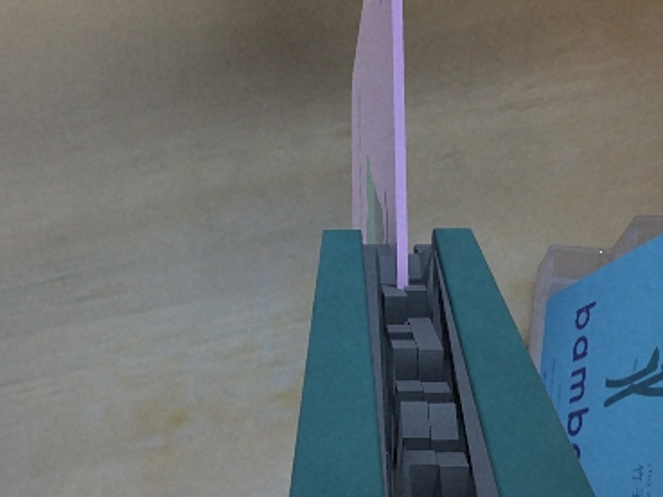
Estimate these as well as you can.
The point at 268,72 and the pink cucumber flash card near 376,72 sit about 27.8 cm from each other.
The pink cucumber flash card near 376,72 sits 10.2 cm from the camera.
The z-distance from the camera to the point at 164,121 is 37.1 cm.
The distance between the lens and the point at 532,447 is 6.0 cm.
The distance from the camera to the point at 268,72 comes out to 37.3 cm.
From the viewpoint of this photo, the point at 54,221 is 35.6 cm away.
